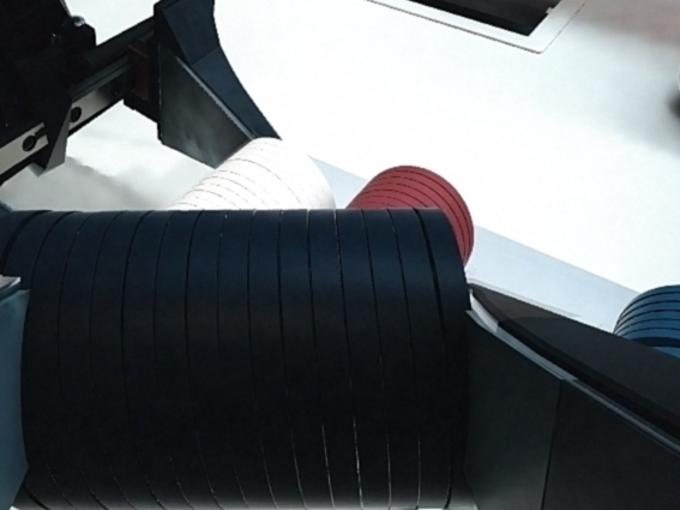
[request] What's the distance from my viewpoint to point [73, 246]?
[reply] Approx. 71 mm.
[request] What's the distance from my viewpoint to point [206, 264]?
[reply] Approx. 70 mm.
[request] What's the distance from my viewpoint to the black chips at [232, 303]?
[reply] Approx. 68 mm.
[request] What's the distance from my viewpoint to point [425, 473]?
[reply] Approx. 71 mm.
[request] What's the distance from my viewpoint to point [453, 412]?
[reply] Approx. 68 mm.
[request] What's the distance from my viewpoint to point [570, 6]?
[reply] Approx. 455 mm.
